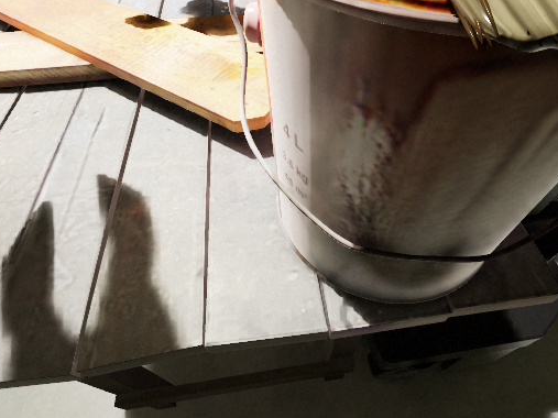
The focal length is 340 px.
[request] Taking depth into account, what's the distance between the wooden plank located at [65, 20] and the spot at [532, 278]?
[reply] Roughly 56.8 cm
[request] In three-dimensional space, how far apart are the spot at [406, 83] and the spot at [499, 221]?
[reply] Roughly 9.4 cm
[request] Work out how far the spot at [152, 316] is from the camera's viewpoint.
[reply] Roughly 24.1 cm
